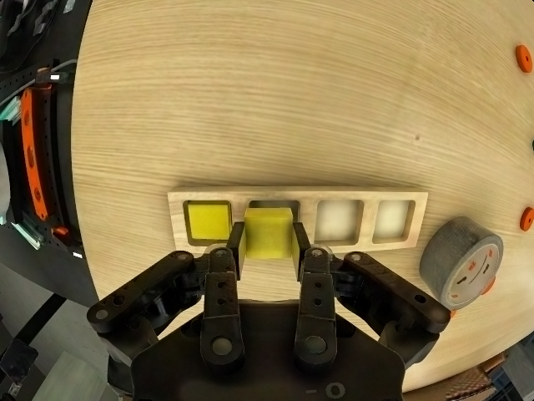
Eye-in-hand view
<question>Which way is the orange disc near (523, 225) from the gripper, left or right?</question>
<answer>right</answer>
<question>how far do the fingers have to go forward to get to the orange disc near (523, 225)
I need it in cm.</question>
<answer>2.0 cm</answer>
<question>Please tell me if, in the camera image, the end effector must shift up or down to be aimed at the orange disc near (523, 225).</question>
<answer>down</answer>
